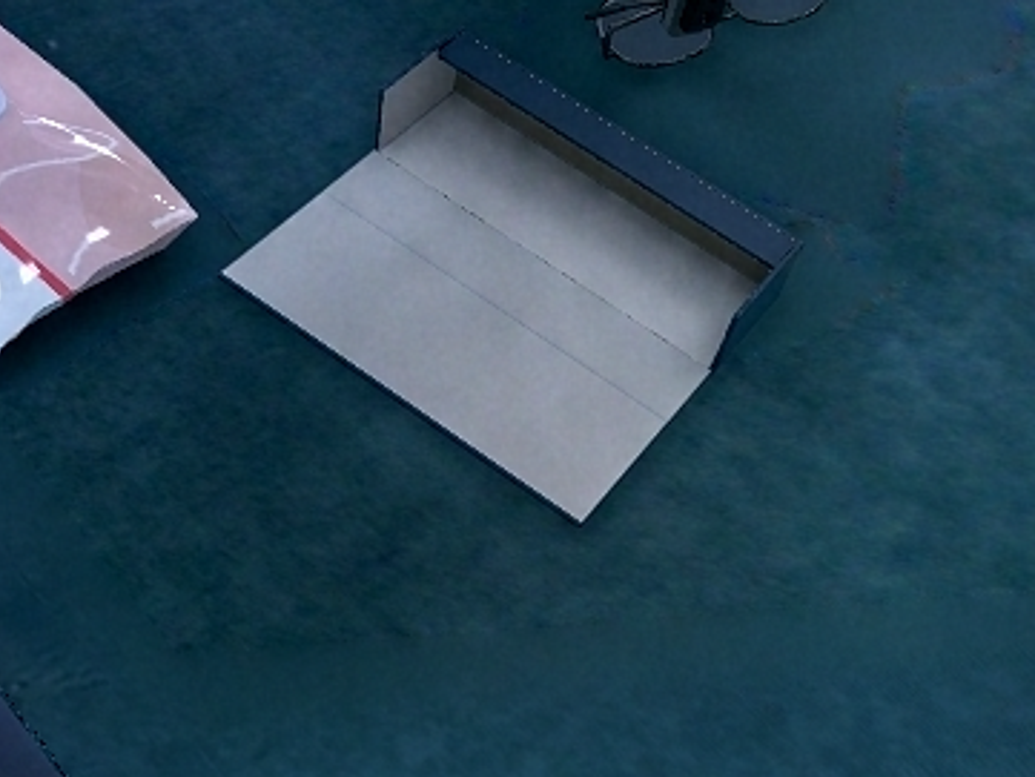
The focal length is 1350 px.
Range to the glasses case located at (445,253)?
48.5 cm
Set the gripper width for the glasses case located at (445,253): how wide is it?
15.2 cm
